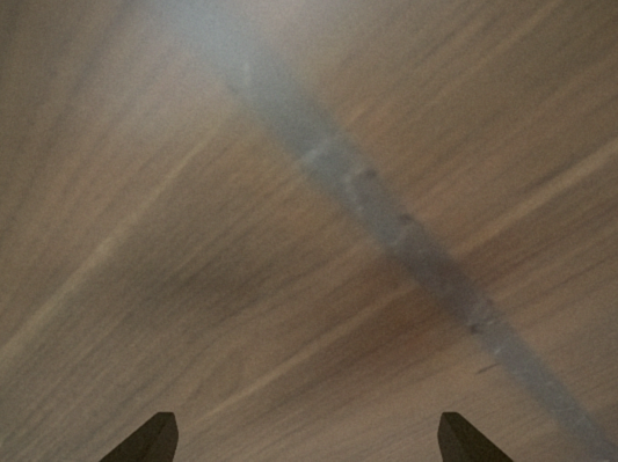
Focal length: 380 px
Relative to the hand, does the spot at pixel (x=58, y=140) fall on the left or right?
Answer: left
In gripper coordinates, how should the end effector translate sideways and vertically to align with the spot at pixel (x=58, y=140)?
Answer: 8.9cm to the left, 5.9cm up
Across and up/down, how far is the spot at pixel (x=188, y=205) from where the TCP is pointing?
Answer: 4.8cm to the left, 3.2cm up
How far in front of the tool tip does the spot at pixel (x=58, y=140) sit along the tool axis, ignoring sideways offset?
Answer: 6.6cm
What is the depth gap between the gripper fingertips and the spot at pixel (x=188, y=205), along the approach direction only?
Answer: 7.1cm
